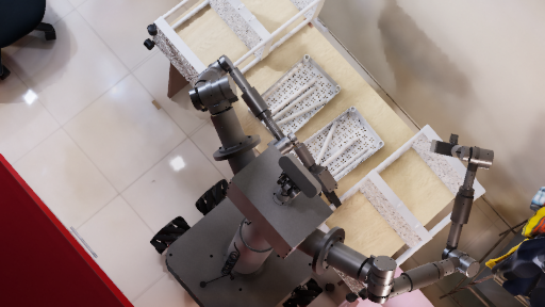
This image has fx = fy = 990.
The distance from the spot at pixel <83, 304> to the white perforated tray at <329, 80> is 1.33 meters.
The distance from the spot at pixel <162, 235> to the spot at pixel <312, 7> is 1.21 meters.
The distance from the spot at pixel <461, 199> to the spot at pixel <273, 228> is 0.65 meters.
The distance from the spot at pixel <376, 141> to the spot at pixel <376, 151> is 0.04 meters.
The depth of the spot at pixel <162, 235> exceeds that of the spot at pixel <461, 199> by 1.07 meters.
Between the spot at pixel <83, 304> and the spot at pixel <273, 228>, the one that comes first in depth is the spot at pixel <273, 228>.
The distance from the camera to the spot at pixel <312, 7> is 3.89 meters.
